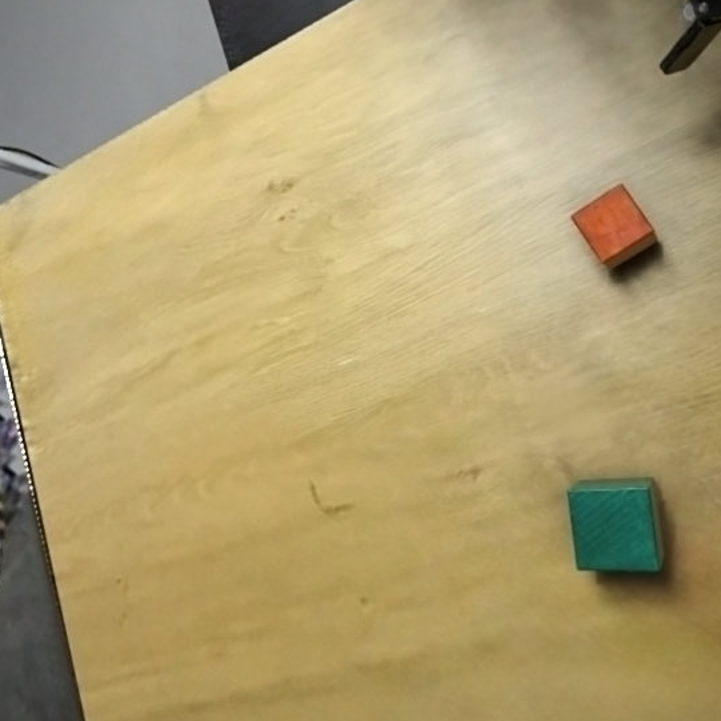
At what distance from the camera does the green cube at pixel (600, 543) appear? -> Roughly 19.3 inches from the viewpoint.
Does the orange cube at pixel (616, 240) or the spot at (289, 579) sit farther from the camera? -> I think the spot at (289, 579).
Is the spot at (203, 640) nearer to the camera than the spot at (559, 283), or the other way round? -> That's the spot at (559, 283).
